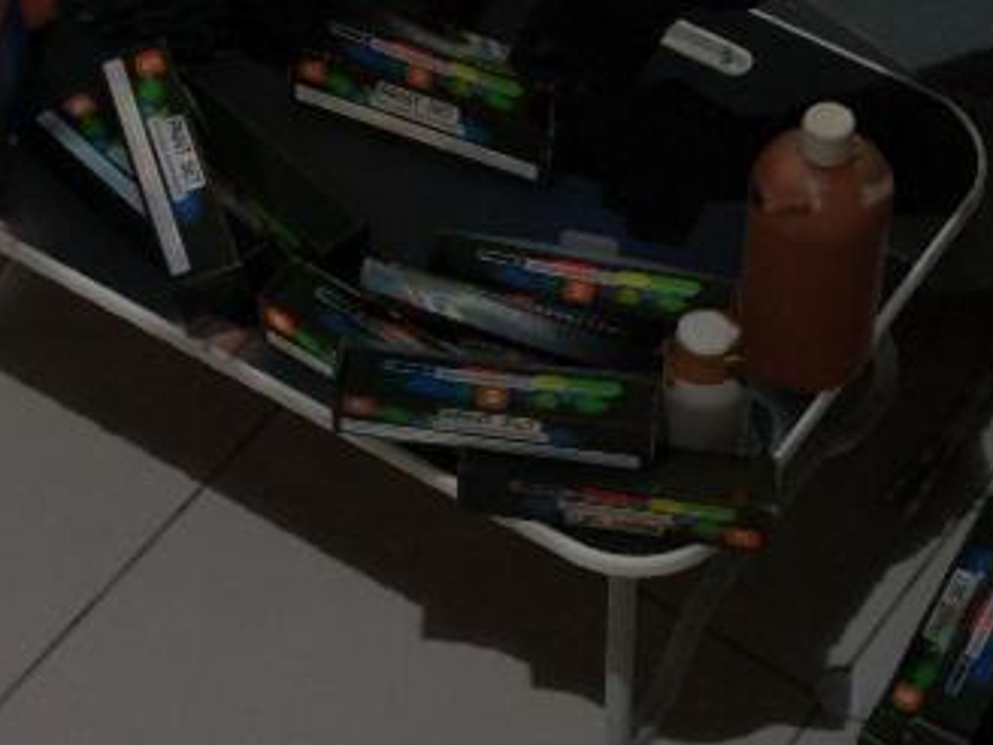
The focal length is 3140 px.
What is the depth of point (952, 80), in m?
1.943
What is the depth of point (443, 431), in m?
1.688
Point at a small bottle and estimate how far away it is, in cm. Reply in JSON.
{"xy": [722, 389], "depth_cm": 167.0}
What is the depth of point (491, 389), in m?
1.673
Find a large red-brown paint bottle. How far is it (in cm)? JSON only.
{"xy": [846, 231], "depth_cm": 165.9}
